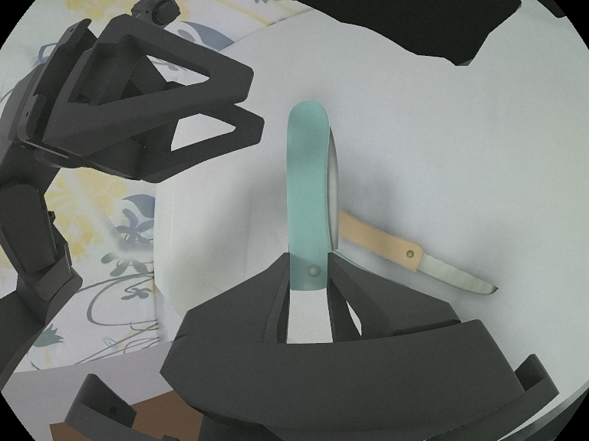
Q1. Out of the surface at (111,93) and the surface at (143,11), which one is the farther away? Answer in a sentence.
A1. The surface at (143,11) is further away.

Q2. How far off is the green folding knife at pixel (306,210) from the surface at (216,335) in millimetres? Answer in a sentence.
A2. I'd say 82 mm.

Q3. How far does the green folding knife at pixel (306,210) lie from the point of view of this shot in millimetres? Answer in a sentence.
A3. It's about 114 mm away.

Q4. Which has more distance from the camera: the surface at (216,335) or the tan folding knife at pixel (455,277)? Tell me briefly.
A4. Farther: the tan folding knife at pixel (455,277)

Q5. ok so the surface at (490,294) and the surface at (363,301), which one is further away from the camera in this shot
Answer in a sentence.
A5. The surface at (490,294) sits farther back.

